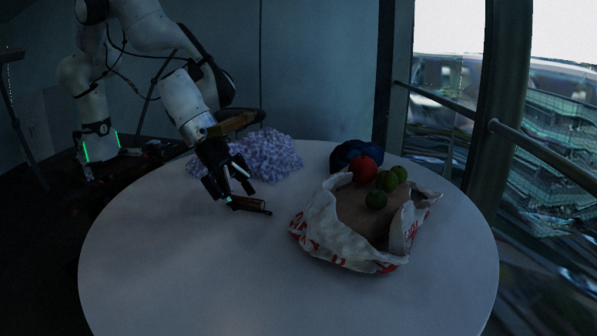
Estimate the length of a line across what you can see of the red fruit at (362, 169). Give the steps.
Physical span ≈ 6.5 cm
Edge pixels: (356, 184), (369, 157)
Span in pixels = √((369 - 356)² + (184 - 157)²) = 30 px
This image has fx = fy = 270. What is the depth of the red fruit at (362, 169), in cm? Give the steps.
Depth = focal length · physical span / span in pixels = 270 · 6.5 / 30 = 58.5 cm
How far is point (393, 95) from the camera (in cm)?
224.3
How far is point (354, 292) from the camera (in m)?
0.398
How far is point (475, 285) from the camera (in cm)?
39.1
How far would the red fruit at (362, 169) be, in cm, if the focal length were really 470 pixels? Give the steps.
Depth = focal length · physical span / span in pixels = 470 · 6.5 / 30 = 101.8 cm
